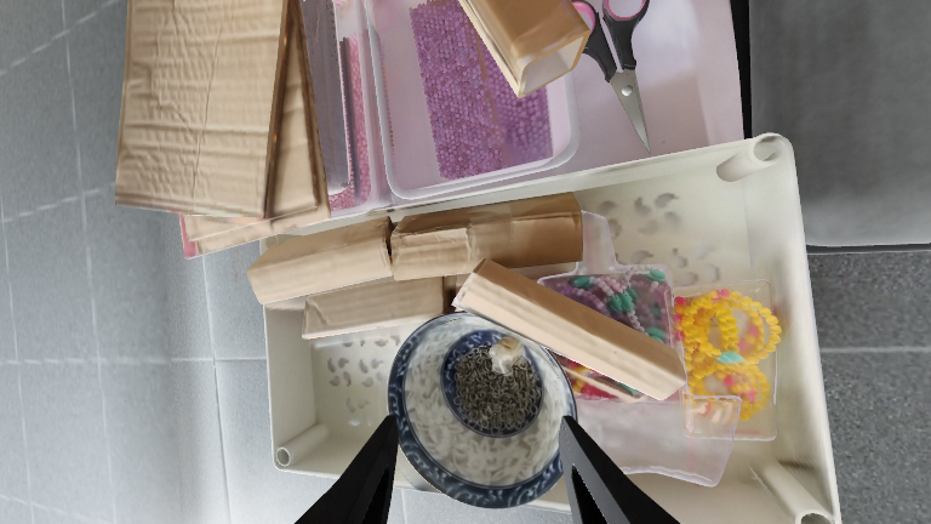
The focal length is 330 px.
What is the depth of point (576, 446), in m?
0.10
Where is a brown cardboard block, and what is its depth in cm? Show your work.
Pixel: (489, 298)
Edge pixels: (466, 280), (683, 384)
Size in pixels = √((683 - 466)² + (384 - 280)²) = 241 px
Real size ≈ 11.6 cm
Depth = focal length × real size / size in pixels = 330 × 11.6 / 241 = 15.9 cm
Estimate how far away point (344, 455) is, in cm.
26.5
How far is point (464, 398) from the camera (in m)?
0.24
